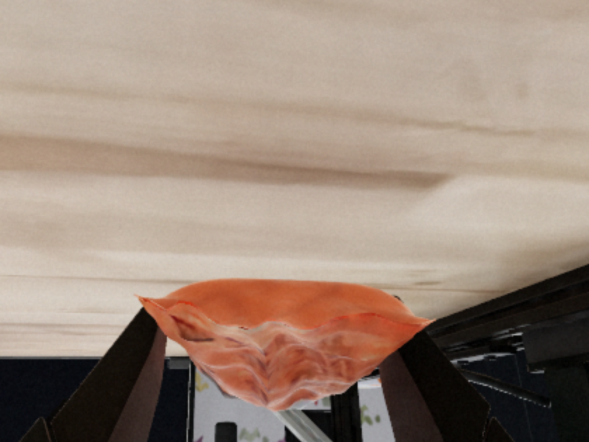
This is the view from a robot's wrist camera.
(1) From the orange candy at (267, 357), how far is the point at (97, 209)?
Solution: 10.7 cm
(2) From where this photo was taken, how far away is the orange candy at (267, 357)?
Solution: 8.6 cm
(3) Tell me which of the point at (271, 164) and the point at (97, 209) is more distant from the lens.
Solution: the point at (97, 209)
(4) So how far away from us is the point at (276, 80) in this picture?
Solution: 10.8 cm
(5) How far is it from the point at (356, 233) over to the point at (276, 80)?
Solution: 10.5 cm
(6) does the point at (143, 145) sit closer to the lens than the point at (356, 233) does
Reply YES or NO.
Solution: YES
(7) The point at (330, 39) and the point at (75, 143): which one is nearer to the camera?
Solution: the point at (330, 39)
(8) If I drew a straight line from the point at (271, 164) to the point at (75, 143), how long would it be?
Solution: 5.2 cm
